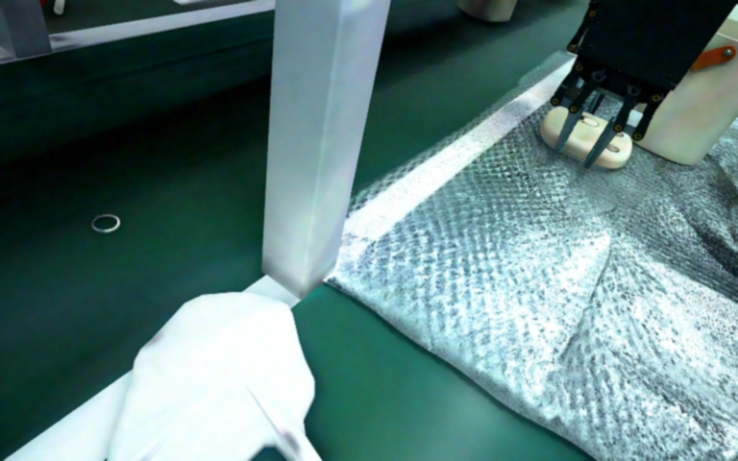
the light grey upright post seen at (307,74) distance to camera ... 235 mm
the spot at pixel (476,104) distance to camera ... 677 mm
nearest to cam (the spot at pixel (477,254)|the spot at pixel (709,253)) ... The spot at pixel (477,254)
